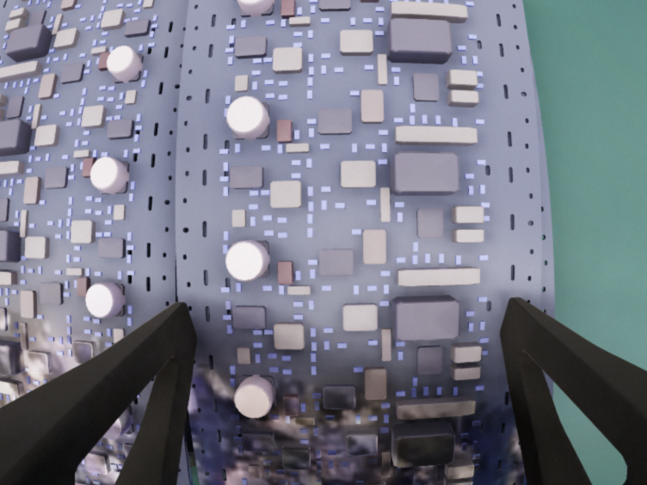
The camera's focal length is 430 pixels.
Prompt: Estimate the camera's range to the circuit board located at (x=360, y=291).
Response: ~11.5 cm

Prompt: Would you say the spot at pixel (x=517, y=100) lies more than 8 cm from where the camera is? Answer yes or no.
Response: Yes

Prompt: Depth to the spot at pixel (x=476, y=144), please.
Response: ~11.2 cm

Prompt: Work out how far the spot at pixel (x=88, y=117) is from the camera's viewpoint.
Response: ~12.4 cm

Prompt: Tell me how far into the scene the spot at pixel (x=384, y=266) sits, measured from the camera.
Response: ~11.4 cm

